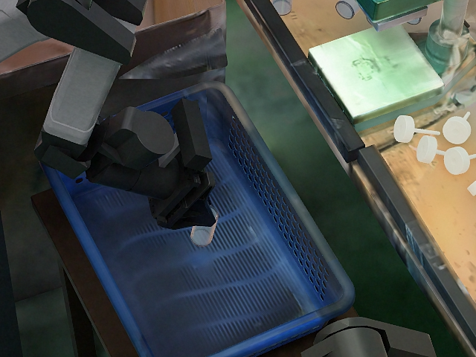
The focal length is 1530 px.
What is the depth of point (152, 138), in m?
1.815
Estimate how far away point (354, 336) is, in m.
1.397
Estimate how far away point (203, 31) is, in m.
2.155
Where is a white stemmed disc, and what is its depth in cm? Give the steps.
Position in the image: (459, 129)
Endpoints: (455, 116), (457, 144)
Apparent size = sqrt((457 - 455)^2 + (144 - 116)^2) = 28 px
Physical size ≈ 3.6 cm
Distance = focal length * physical size / apparent size = 1530 * 3.6 / 28 = 196.7 cm
